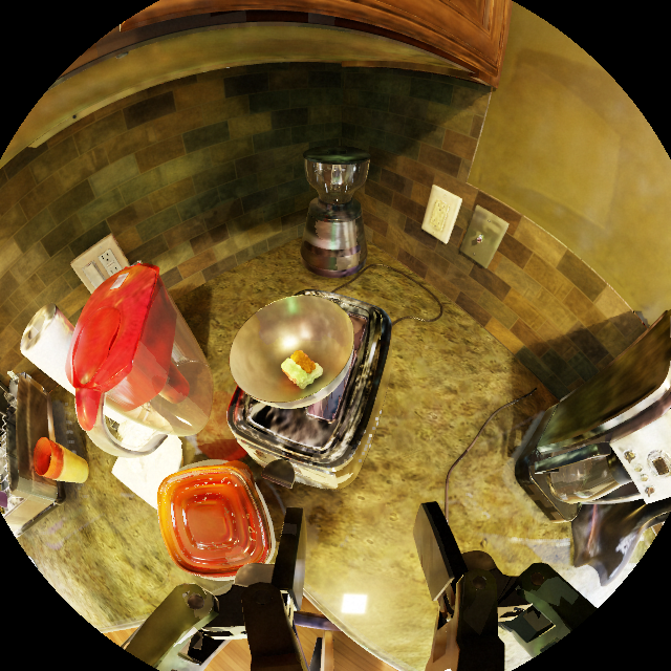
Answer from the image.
distance camera pixel (x=505, y=202)
Report lengths in cm.
Answer:
36.9
Could you estimate how far the pitcher at (x=173, y=396) is from the camera, in cm?
Answer:
29.6
What's the distance from my viewpoint to the metal bowl at (x=311, y=330), in cm?
Answer:
29.3
Tell me whether the plastic container at (x=210, y=506) is closer to the camera than the kitchen appliance at (x=343, y=240). Return a boolean.
Answer:
True
